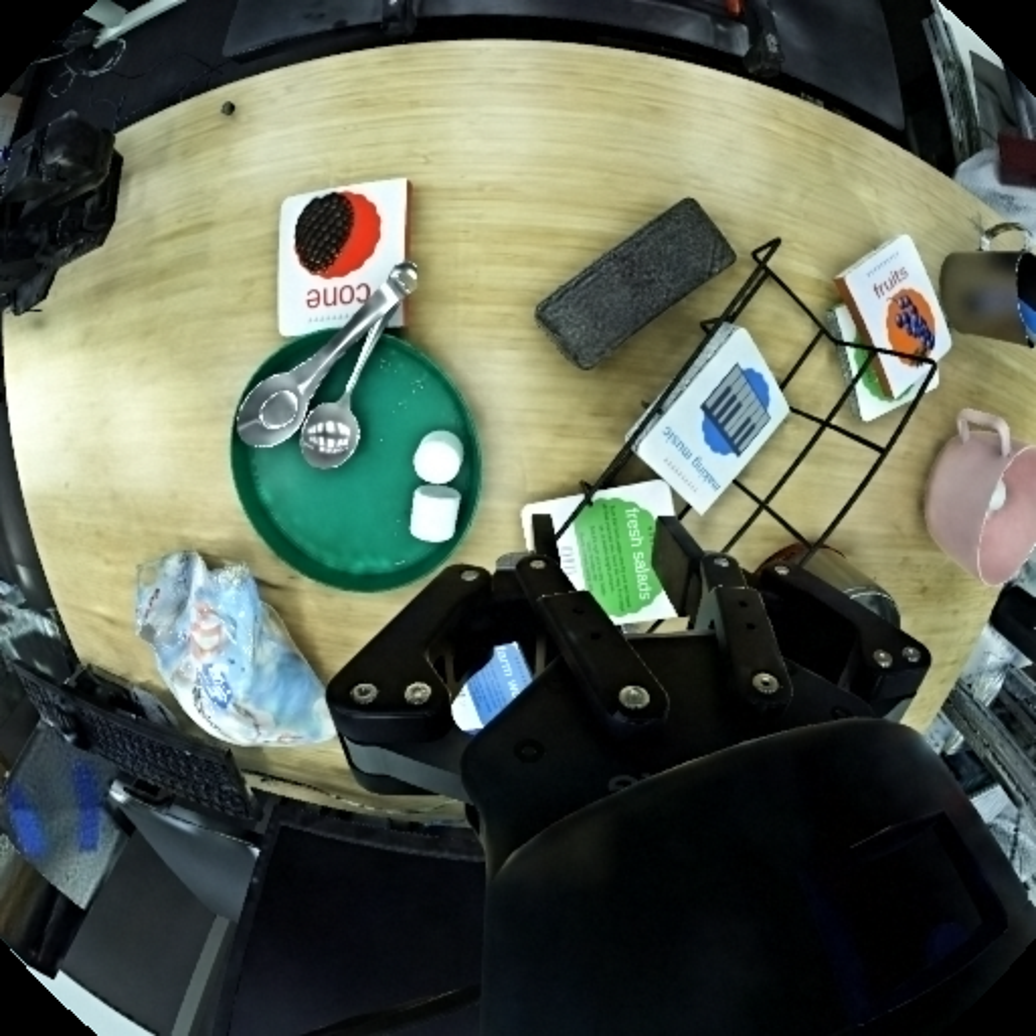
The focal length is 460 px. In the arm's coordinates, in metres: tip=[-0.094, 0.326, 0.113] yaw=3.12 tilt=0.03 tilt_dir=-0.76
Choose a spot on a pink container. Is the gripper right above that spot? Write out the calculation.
Pink container: at (964, 468)
Going straight down, the gripper lands at: (570, 451)
Offset right in the picture ≈ 0.323 m
Offset up in the picture ≈ 0.022 m (as if seen from straight overhead; perspective puts the point's pixel below the landing spot)
Picture right, in the arm's axes = (cos(yaw), sin(yaw)) = (cos(3.12), sin(3.12)) = (-1.000, 0.022)
Picture up, in the arm's axes = (-sin(yaw), cos(yaw)) = (-0.022, -1.000)
Move = offset right × picture right + offset up × picture up = 0.323 × (-1.000, 0.022) + 0.022 × (-0.022, -1.000) = (-0.323, -0.015) m
New position = tip + move = (-0.094, 0.326) + (-0.323, -0.015) = (-0.417, 0.311) m
Distance to move = √((-0.323)² + (-0.015)²) = 0.323 m
Lined up (within 0.02 m)? 0.323 ≥ 0.02, so no
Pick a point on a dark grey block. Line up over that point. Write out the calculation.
Dark grey block: at (632, 296)
Going straight down, the gripper lands at: (570, 451)
Offset right in the picture ≈ 0.030 m
Offset up in the picture ≈ 0.101 m
Picture right, in the arm's axes = (cos(yaw), sin(yaw)) = (cos(3.12), sin(3.12)) = (-1.000, 0.022)
Picture up, in the arm's axes = (-sin(yaw), cos(yaw)) = (-0.022, -1.000)
Move = offset right × picture right + offset up × picture up = 0.030 × (-1.000, 0.022) + 0.101 × (-0.022, -1.000) = (-0.032, -0.100) m
New position = tip + move = (-0.094, 0.326) + (-0.032, -0.100) = (-0.126, 0.226) m
Distance to move = √((-0.032)² + (-0.100)²) = 0.105 m
Lined up already (within 0.02 m)? 0.105 ≥ 0.02, so no
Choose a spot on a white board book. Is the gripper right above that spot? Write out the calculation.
White board book: at (733, 425)
Going straight down, the gripper lands at: (570, 451)
Offset right in the picture ≈ 0.100 m
Offset up in the picture ≈ 0.028 m
Picture right, in the arm's axes = (cos(yaw), sin(yaw)) = (cos(3.12), sin(3.12)) = (-1.000, 0.022)
Picture up, in the arm's axes = (-sin(yaw), cos(yaw)) = (-0.022, -1.000)
Move = offset right × picture right + offset up × picture up = 0.100 × (-1.000, 0.022) + 0.028 × (-0.022, -1.000) = (-0.101, -0.026) m
New position = tip + move = (-0.094, 0.326) + (-0.101, -0.026) = (-0.195, 0.300) m
Distance to move = √((-0.101)² + (-0.026)²) = 0.104 m
Lined up (within 0.02 m)? 0.104 ≥ 0.02, so no
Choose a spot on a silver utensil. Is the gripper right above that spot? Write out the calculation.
Silver utensil: at (284, 411)
Going straight down, the gripper lands at: (570, 451)
Offset right in the picture ≈ -0.198 m
Offset up in the picture ≈ 0.031 m
Picture right, in the arm's axes = (cos(yaw), sin(yaw)) = (cos(3.12), sin(3.12)) = (-1.000, 0.022)
Picture up, in the arm's axes = (-sin(yaw), cos(yaw)) = (-0.022, -1.000)
Move = offset right × picture right + offset up × picture up = -0.198 × (-1.000, 0.022) + 0.031 × (-0.022, -1.000) = (0.197, -0.035) m
New position = tip + move = (-0.094, 0.326) + (0.197, -0.035) = (0.103, 0.291) m
Distance to move = √(0.197² + (-0.035)²) = 0.200 m
Lined up (within 0.02 m)? 0.200 ≥ 0.02, so no
